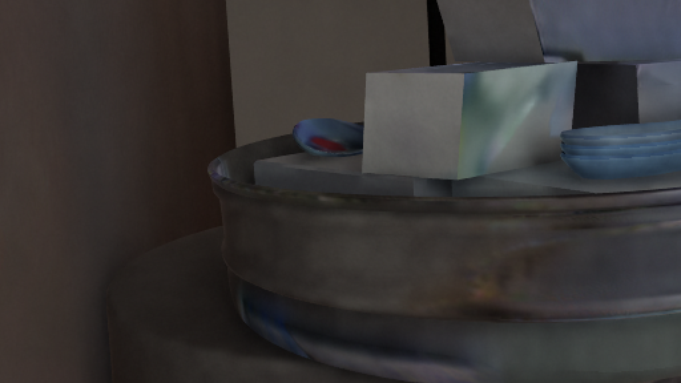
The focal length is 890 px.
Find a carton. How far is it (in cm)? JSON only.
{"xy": [482, 123], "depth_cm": 45.7}
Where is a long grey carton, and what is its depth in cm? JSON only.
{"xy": [542, 9], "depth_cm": 46.2}
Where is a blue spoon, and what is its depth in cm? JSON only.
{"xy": [327, 134], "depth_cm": 58.5}
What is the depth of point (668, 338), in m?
0.379
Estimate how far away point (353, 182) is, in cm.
50.6
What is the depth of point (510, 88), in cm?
46.1
